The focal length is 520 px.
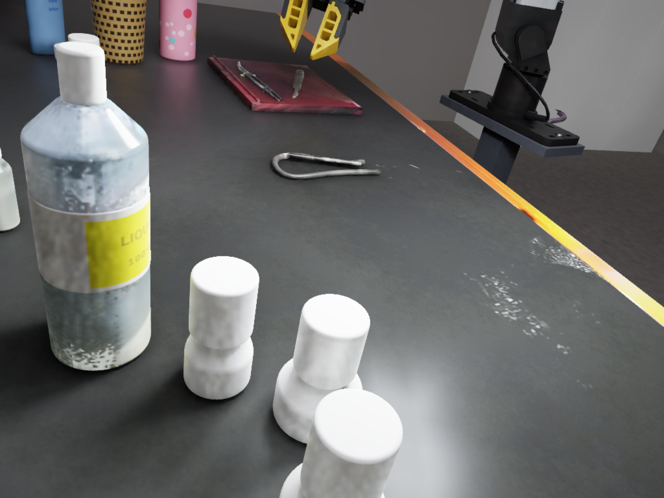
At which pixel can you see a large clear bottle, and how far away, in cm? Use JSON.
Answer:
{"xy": [102, 188], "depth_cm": 19.6}

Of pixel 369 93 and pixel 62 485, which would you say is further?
pixel 369 93

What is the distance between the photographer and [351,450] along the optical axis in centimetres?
15.4

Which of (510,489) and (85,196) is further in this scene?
(510,489)

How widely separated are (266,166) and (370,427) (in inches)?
13.70

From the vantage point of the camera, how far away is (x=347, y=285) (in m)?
0.339

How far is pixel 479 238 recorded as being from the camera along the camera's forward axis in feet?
1.404

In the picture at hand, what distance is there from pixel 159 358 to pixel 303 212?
18.8cm

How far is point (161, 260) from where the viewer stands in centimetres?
32.6

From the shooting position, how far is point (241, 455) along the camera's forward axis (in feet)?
0.723

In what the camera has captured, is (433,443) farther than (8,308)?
No

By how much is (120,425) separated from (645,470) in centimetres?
24.7

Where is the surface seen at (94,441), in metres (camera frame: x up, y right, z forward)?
(-0.079, -0.098, 0.214)

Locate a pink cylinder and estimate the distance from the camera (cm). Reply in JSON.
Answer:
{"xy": [182, 47], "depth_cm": 71.6}

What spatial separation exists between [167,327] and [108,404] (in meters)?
0.056

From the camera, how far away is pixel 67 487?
0.196 metres

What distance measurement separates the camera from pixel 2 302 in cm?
27.2

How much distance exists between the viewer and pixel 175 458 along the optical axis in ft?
0.701

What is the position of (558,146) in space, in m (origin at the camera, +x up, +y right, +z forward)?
(0.133, 0.295, 0.674)
